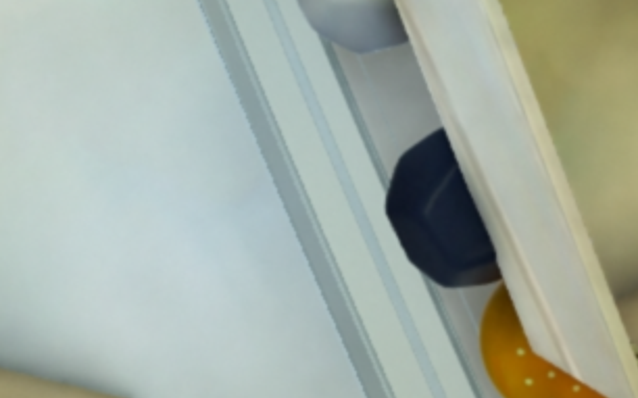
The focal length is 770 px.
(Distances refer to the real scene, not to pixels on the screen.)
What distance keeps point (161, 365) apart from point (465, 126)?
0.162 m

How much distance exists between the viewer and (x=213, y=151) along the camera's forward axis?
1.000 ft

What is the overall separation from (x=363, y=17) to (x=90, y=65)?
11.9 centimetres

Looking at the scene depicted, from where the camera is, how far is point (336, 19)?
0.838 ft

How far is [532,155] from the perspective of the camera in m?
0.193

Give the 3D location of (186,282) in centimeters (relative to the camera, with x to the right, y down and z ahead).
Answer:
(-5.2, 3.2, 31.0)

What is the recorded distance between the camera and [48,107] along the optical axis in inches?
12.13

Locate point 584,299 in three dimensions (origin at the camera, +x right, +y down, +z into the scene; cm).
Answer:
(6.8, 2.5, 20.1)

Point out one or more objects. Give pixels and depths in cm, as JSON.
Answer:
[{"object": "dark ball", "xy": [440, 203], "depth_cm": 24.9}]

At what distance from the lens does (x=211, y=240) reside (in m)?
0.308

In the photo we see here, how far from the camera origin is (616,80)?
0.251 meters

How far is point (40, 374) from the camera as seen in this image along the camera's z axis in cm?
31.8

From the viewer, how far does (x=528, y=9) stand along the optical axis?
24.3 centimetres

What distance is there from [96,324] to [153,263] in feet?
0.109
